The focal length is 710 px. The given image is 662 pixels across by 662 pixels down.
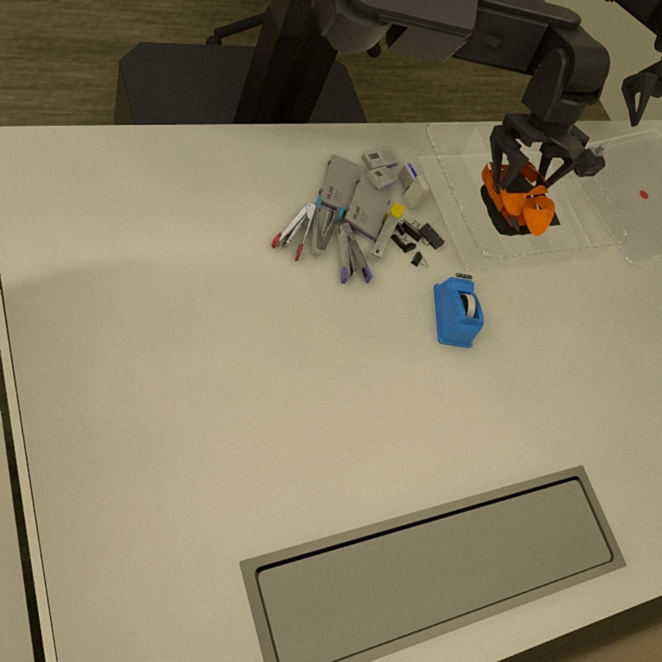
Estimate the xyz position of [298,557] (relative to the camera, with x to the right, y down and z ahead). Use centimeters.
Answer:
(-3.7, 25.7, 80.7)

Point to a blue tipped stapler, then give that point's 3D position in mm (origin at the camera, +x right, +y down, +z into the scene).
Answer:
(322,238), at (-12, -130, 1000)

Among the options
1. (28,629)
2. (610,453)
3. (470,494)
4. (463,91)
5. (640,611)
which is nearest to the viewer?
(28,629)

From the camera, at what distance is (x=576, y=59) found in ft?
2.776

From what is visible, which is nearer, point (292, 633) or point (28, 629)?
point (28, 629)

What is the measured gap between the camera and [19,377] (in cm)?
79.6

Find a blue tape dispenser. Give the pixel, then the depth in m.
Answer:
(458, 321), 0.974 m

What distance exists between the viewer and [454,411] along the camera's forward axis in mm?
963

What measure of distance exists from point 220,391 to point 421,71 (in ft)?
6.239

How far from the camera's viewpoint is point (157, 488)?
0.791m

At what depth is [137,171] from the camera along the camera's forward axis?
971 millimetres

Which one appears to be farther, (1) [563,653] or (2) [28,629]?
(1) [563,653]

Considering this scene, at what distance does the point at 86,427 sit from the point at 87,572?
156mm

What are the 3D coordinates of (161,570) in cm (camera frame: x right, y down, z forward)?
(-18.0, 25.4, 75.4)

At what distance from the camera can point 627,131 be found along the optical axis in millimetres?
1383

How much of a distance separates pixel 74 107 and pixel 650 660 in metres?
1.816

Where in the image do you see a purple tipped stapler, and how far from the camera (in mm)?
(349, 266), 992 mm

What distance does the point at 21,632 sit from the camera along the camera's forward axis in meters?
0.688

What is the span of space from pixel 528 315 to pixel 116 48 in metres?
1.546

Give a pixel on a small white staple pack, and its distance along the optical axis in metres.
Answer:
(410, 201), 1.094 metres

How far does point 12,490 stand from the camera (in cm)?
143.7
